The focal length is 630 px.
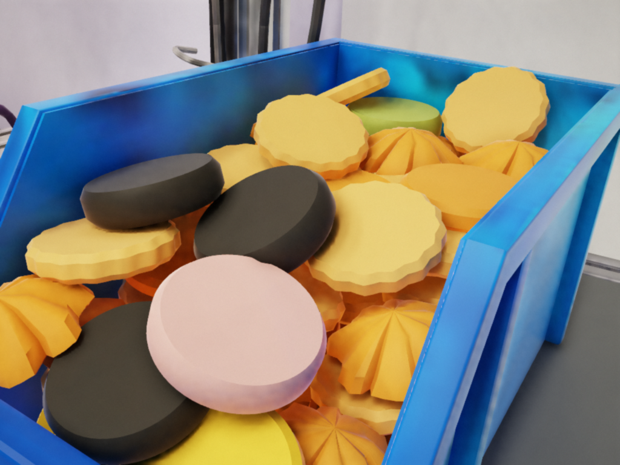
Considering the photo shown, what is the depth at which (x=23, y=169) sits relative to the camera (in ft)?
0.625

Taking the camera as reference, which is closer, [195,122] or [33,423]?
[33,423]

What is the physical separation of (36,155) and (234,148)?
8.7 cm

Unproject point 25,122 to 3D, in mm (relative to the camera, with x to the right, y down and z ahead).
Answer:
(-86, -33, 192)

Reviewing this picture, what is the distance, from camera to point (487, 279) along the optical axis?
0.125 meters

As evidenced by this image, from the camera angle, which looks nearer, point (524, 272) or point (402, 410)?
point (402, 410)

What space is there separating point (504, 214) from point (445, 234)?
51 millimetres

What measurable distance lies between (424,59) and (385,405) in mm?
186

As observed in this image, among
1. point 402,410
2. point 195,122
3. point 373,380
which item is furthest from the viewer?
point 195,122

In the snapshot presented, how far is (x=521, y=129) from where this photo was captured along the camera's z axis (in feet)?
0.864

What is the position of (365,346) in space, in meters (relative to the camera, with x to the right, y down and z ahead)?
(0.016, 0.033, 0.180)

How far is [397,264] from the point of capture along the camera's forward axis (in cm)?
18.0

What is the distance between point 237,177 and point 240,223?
0.055 metres

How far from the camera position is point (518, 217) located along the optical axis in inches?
5.50

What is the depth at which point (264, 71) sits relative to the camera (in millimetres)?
279

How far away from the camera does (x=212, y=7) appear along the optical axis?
35.0 centimetres

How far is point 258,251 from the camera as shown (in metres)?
0.176
